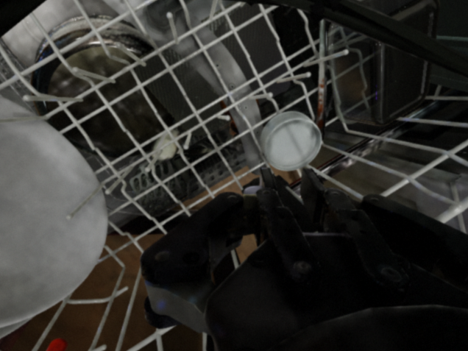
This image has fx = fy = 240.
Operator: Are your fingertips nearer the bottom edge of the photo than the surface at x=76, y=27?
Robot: yes
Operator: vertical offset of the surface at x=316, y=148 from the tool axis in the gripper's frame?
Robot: down by 1.8 centimeters
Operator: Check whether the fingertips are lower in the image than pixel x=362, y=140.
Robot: yes
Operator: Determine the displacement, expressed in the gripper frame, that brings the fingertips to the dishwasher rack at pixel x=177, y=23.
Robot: left by 10.6 centimeters; up by 12.6 centimeters; forward by 16.6 centimeters
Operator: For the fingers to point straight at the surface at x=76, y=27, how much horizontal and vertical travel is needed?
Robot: left by 28.9 centimeters; up by 13.7 centimeters
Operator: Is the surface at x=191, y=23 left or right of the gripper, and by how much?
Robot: left by 9.1 centimeters
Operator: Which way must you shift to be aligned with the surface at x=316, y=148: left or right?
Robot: right
